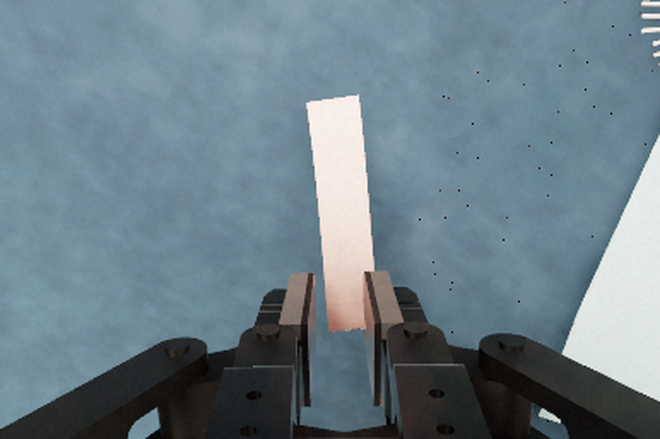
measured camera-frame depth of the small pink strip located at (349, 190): 6 inches
